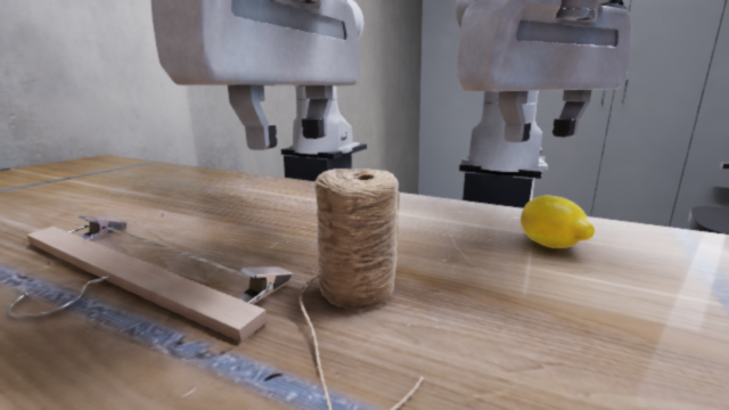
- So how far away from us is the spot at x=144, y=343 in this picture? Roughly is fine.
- 28 cm.
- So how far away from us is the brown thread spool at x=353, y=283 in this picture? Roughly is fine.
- 31 cm.
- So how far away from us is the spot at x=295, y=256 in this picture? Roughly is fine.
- 42 cm.
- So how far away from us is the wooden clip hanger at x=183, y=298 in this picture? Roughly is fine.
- 31 cm.
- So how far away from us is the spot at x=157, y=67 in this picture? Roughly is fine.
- 116 cm.
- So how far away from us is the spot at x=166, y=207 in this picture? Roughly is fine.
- 59 cm.
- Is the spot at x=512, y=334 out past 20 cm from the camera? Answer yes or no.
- Yes.
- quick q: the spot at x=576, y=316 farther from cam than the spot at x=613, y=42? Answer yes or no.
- No.
